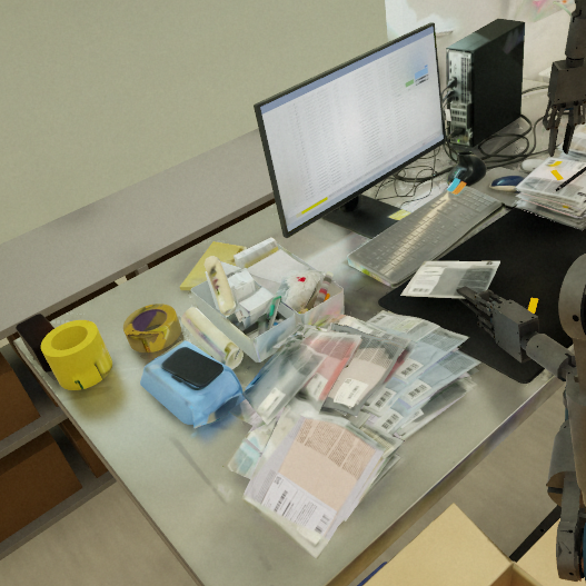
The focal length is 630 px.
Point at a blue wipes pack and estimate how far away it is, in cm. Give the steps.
Location: (215, 385)
Endpoints: (170, 410), (215, 359)
Span in the image = sqrt((215 - 170)^2 + (410 - 359)^2) = 68 px
Actual span ≈ 13.2 cm
Depth = focal length * actual span / span in the image = 630 * 13.2 / 68 = 122.3 cm
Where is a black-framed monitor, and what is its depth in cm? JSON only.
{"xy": [373, 102], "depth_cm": 155.2}
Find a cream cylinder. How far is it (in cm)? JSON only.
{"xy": [221, 347], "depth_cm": 129.2}
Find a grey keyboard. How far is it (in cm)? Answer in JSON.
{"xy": [464, 215], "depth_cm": 162.6}
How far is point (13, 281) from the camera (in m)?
1.884
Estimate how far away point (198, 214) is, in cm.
205.3
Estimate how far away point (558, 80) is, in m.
1.361
